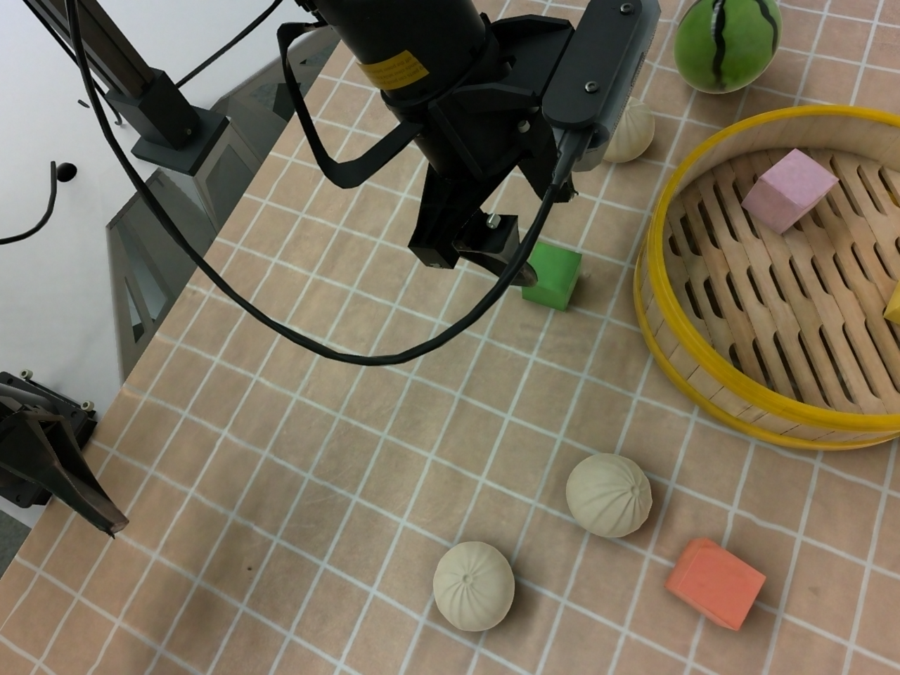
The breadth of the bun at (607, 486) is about 5.1 cm.
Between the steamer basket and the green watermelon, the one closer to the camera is the steamer basket.
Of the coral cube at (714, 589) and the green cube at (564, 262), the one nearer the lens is the coral cube.
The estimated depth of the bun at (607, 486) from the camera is 34.2 cm.
